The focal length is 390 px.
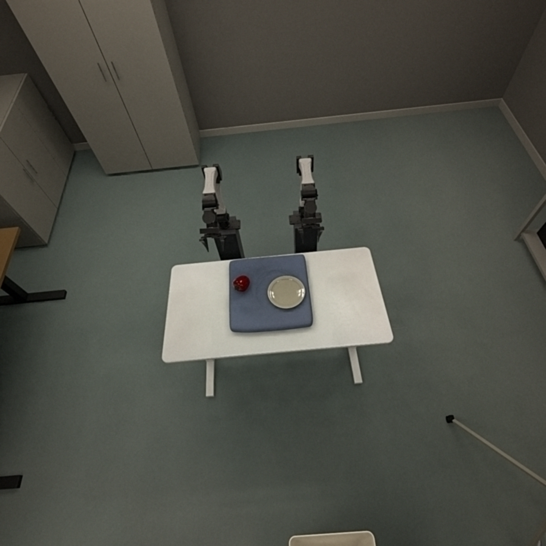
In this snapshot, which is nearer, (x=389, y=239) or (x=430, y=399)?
(x=430, y=399)

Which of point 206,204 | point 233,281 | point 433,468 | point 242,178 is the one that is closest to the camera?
point 206,204

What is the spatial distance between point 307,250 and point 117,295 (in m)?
1.560

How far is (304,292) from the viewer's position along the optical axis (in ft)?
6.612

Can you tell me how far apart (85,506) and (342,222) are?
104.45 inches

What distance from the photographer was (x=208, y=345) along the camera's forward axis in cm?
196.3

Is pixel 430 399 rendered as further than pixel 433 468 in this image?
Yes

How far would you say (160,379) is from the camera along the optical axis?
2.636m

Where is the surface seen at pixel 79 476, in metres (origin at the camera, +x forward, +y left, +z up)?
(2.347, 1.180, -1.237)

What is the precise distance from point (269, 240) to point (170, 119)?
131.9 cm

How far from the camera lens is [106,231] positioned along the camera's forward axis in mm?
3371

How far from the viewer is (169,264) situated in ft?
10.293

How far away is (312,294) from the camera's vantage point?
208.1 centimetres

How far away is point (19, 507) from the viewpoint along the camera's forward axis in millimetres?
2279

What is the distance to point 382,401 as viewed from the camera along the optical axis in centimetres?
246.2

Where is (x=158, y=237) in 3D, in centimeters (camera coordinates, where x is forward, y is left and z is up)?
(329.6, 97.6, 30.5)

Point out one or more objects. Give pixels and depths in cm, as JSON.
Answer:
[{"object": "plate", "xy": [285, 289], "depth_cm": 204.5}]

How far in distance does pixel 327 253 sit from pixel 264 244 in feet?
3.447
